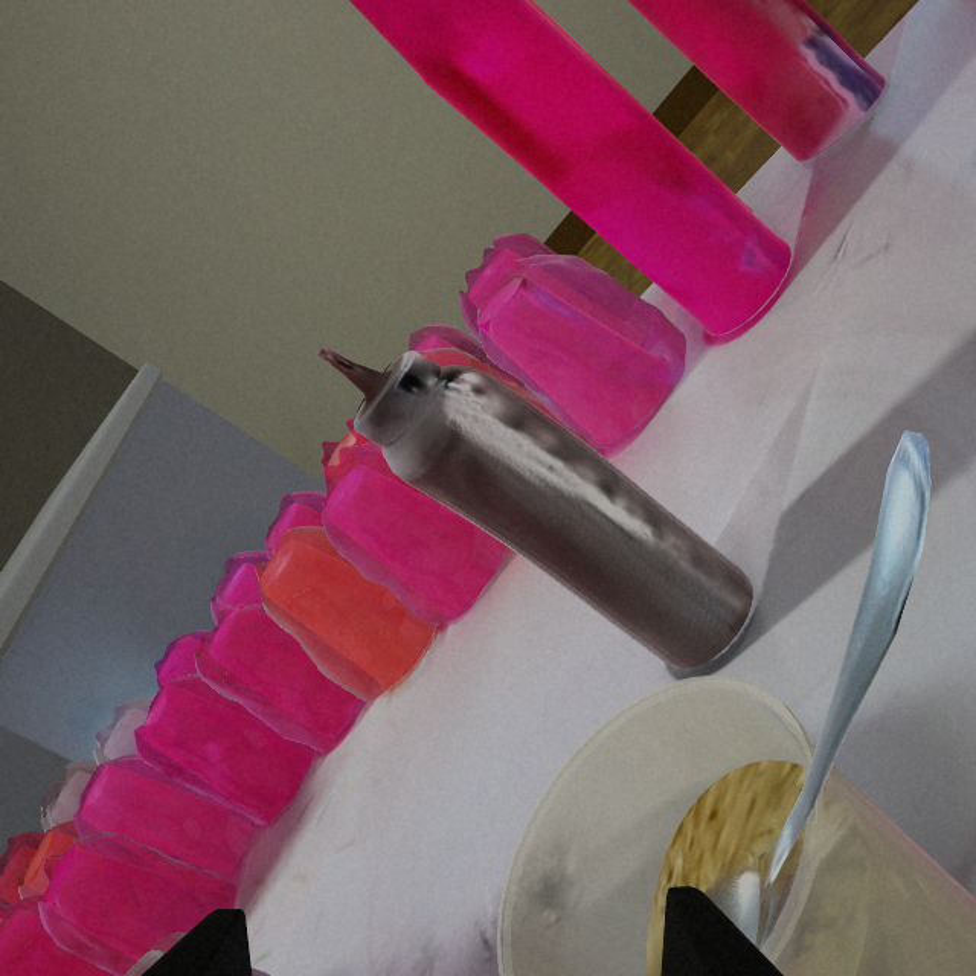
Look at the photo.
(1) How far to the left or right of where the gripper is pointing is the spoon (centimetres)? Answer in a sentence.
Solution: The off-center distance of the spoon from the gripper centerline is 7.0 centimetres to the right.
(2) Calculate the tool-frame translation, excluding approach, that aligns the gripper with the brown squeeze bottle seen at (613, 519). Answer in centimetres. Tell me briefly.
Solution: You'd move 5.6 centimetres to the right and 9.7 centimetres down.
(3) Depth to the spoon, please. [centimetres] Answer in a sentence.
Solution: In this image, the depth of the spoon is roughly 18.3 centimetres.
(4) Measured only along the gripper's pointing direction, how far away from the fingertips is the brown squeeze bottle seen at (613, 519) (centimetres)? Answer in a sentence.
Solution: The remaining forward travel before the fingers are even with the brown squeeze bottle seen at (613, 519) is 34.1 centimetres.
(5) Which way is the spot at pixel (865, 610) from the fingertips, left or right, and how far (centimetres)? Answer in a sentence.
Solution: The off-center distance of the spot at pixel (865, 610) from the gripper centerline is 7.0 centimetres to the right.
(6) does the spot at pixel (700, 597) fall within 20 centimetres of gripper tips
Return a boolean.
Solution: false
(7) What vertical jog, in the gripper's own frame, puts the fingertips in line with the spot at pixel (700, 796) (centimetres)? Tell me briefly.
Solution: The gripper should go 11.1 centimetres down.
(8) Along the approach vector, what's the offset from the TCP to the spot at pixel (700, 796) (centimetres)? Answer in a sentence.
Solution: Counting only the direction the gripper points, the spot at pixel (700, 796) is ahead of the jaw tips by 17.1 centimetres.
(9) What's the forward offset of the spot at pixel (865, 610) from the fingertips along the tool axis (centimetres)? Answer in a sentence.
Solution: Along where the gripper points, the separation between its tips and the spot at pixel (865, 610) is 8.9 centimetres.
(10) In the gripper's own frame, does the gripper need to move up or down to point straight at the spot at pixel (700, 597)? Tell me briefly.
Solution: The gripper should go down.
